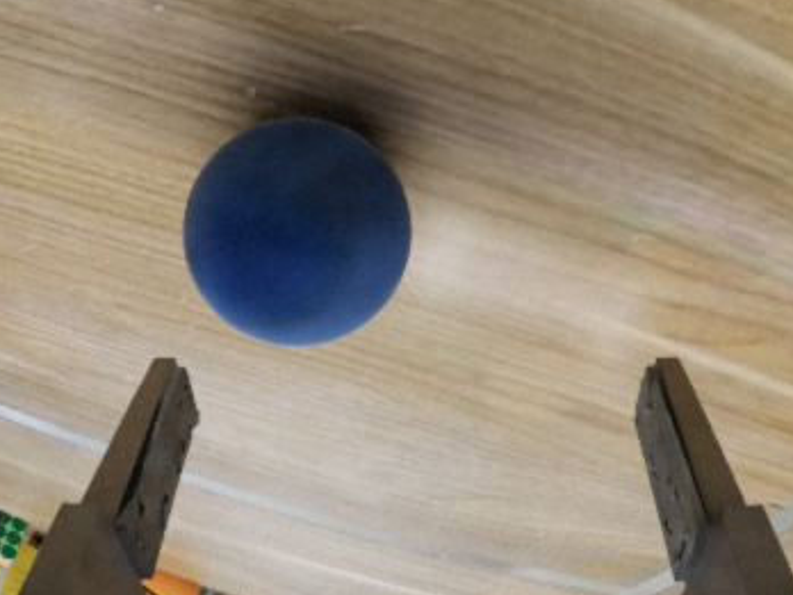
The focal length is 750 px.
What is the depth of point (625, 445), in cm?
30.1
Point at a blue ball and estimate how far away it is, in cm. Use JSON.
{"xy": [260, 206], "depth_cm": 15.8}
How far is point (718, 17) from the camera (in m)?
0.150
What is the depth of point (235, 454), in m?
0.375
